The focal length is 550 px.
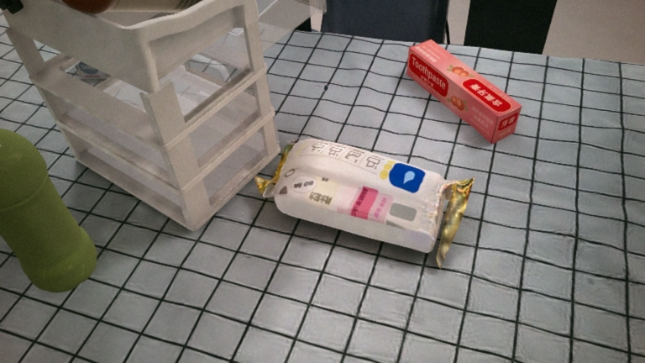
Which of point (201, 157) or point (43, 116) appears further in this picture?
point (43, 116)

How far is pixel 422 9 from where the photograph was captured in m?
1.02

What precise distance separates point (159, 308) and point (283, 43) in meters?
0.47

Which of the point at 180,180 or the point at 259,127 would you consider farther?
the point at 259,127

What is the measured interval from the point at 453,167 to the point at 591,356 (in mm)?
253

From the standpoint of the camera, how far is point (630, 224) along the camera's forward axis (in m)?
0.57

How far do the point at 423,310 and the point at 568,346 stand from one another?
0.429ft

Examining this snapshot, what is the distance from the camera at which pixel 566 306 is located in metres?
0.52

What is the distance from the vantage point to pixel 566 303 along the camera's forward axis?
0.52m

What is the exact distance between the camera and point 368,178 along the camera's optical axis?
57.1 centimetres

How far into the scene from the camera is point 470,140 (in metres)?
0.68

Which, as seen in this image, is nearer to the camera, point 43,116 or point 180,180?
point 180,180

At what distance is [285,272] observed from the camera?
1.833ft

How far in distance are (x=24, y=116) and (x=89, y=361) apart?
41.8 cm

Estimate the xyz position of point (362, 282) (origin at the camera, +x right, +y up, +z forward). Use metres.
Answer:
(0.040, -0.101, 0.545)

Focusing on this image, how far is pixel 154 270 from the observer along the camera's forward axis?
1.864 ft

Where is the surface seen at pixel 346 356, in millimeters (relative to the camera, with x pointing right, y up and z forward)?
(22, -158, 493)

